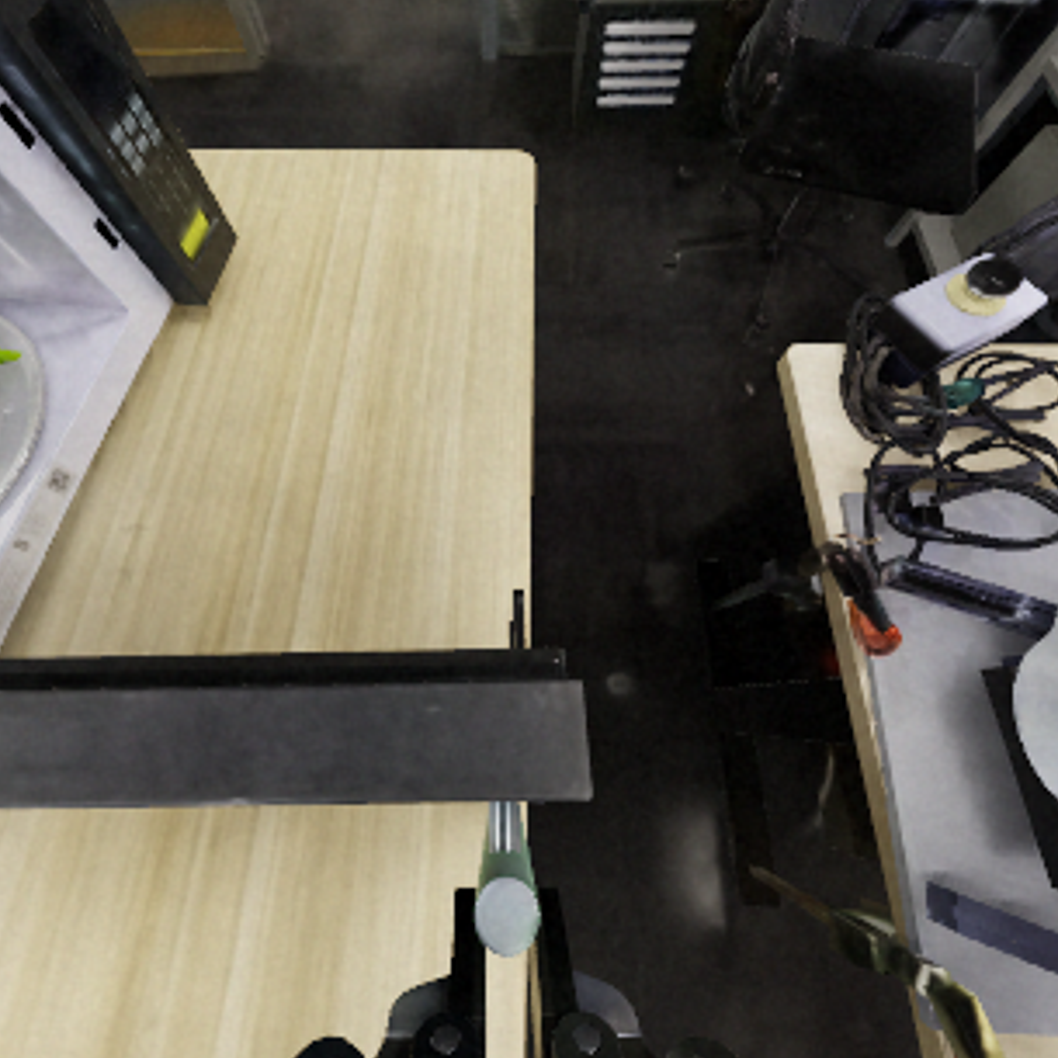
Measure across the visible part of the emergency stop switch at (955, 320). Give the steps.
Physical size ≈ 8.1 cm
Opposite edges: (934, 277), (972, 353)
Apparent size = sqrt((972 - 934)^2 + (353 - 277)^2) = 85 px
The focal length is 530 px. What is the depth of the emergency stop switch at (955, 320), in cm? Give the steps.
Depth = focal length * physical size / apparent size = 530 * 8.1 / 85 = 50.5 cm
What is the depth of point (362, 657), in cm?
12.1
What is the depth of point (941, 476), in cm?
46.5
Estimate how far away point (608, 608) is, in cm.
124.9
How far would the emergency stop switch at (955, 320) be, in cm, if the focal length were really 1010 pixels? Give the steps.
Depth = focal length * physical size / apparent size = 1010 * 8.1 / 85 = 96.2 cm
